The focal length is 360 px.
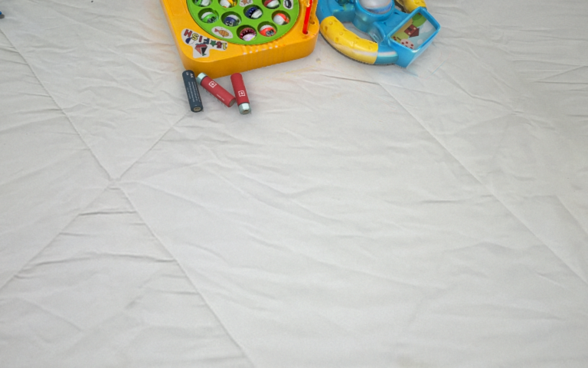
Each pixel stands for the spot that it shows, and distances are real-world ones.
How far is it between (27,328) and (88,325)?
49 mm

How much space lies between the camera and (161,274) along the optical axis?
1.132ft

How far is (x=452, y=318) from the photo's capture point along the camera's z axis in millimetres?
368

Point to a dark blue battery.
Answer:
[190,77]

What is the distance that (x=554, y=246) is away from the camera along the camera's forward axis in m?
0.42

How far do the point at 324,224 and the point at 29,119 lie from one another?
0.33 m

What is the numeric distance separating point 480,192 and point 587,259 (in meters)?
0.14

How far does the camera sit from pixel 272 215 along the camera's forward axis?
1.254 ft

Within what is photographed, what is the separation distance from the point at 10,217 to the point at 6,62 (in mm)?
183

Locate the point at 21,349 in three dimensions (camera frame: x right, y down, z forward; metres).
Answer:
(-0.229, 0.139, 0.307)

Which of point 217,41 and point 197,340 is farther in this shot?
point 217,41

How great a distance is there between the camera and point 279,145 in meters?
0.41

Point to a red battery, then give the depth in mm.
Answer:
(214, 91), 413 mm

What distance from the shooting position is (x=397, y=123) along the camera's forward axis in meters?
0.45

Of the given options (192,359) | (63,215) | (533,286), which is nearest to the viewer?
(192,359)

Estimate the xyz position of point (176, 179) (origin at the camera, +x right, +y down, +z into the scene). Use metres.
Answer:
(-0.123, -0.005, 0.382)

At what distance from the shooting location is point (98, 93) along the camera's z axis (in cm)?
40.5

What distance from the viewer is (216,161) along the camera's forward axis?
0.40m

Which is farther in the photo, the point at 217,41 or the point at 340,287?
the point at 217,41
